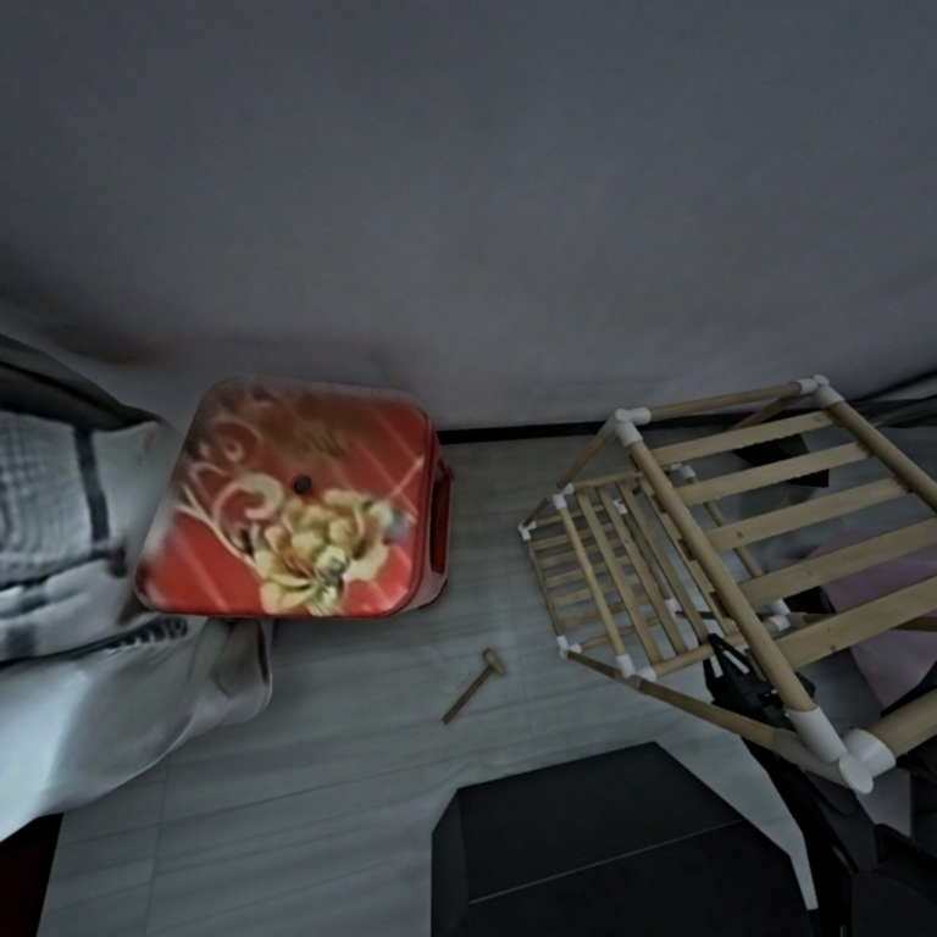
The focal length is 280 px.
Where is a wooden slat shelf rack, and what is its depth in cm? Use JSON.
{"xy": [890, 611], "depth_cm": 26.9}
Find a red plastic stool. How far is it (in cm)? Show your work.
Pixel: (344, 545)
Opposite edges: (288, 618), (302, 380)
Apparent size = √((302 − 288)² + (618 − 380)²) = 238 px
Real size ≈ 30.0 cm
Distance = focal length × real size / apparent size = 280 × 30.0 / 238 = 35.3 cm
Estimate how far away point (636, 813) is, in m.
0.51
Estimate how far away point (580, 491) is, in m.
0.59
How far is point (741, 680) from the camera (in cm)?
42.0
